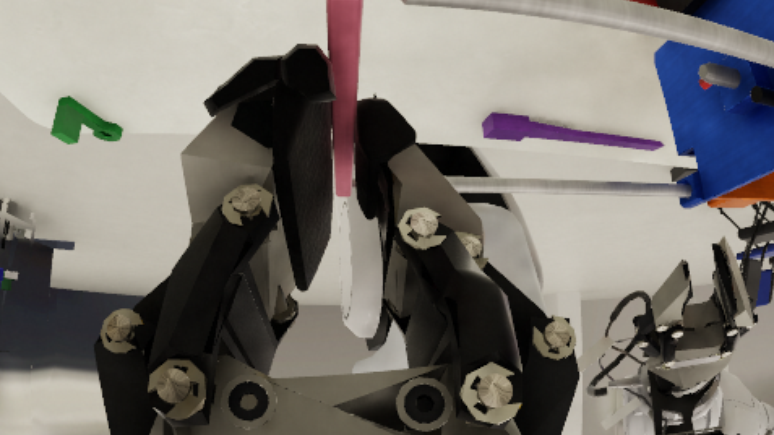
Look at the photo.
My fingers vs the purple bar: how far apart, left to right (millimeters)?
122 mm to the right
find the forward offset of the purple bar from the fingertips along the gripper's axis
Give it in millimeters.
~156 mm
